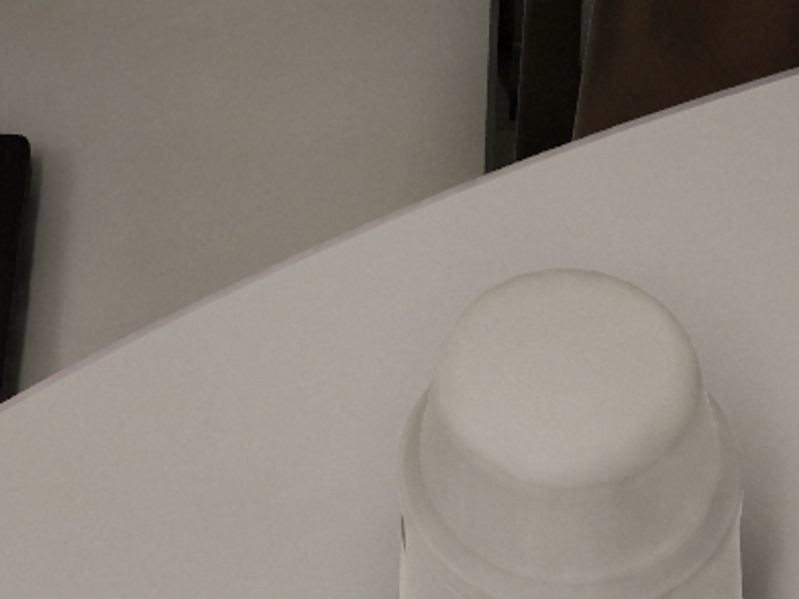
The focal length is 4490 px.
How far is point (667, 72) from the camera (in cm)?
75.2
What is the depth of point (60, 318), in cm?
101.3
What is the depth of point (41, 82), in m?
1.06
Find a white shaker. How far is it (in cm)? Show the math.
Pixel: (543, 565)
Edge pixels: (401, 565), (739, 565)
Apparent size = 739 − 401 = 338 px
Physical size ≈ 3.8 cm
Depth = focal length × physical size / apparent size = 4490 × 3.8 / 338 = 50.5 cm
